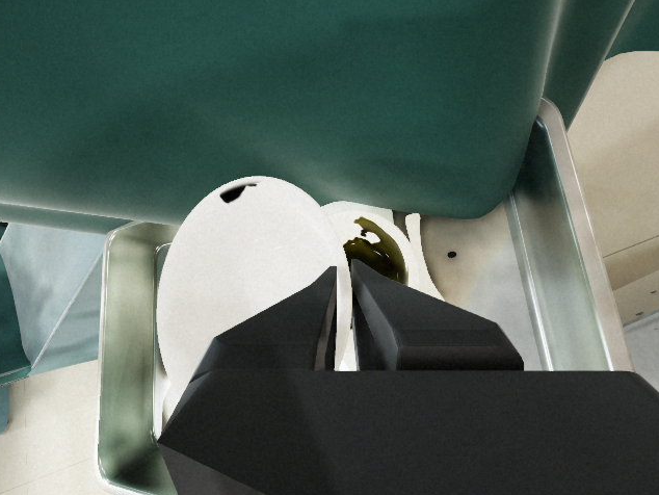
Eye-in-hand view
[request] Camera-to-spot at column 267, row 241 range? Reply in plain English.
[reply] The camera depth at the spot at column 267, row 241 is 177 millimeters.
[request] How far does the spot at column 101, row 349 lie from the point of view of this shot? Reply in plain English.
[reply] The distance from the camera to the spot at column 101, row 349 is 369 millimeters.
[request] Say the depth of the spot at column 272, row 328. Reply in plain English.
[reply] The range from the camera to the spot at column 272, row 328 is 56 millimeters.
